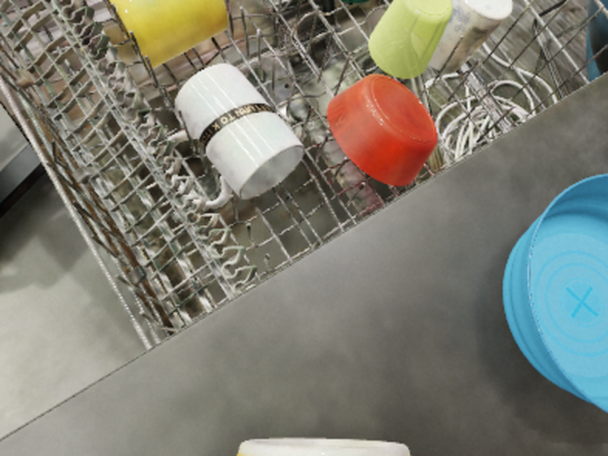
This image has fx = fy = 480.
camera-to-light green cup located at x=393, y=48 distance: 51.7 cm.
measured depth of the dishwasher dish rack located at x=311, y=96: 56.8 cm.
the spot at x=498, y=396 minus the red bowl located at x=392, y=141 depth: -19.2 cm.
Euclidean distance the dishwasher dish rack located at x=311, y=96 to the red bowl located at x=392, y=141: 17.0 cm.
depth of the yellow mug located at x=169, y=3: 48.0 cm.
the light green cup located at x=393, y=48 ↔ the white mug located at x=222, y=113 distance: 20.5 cm.
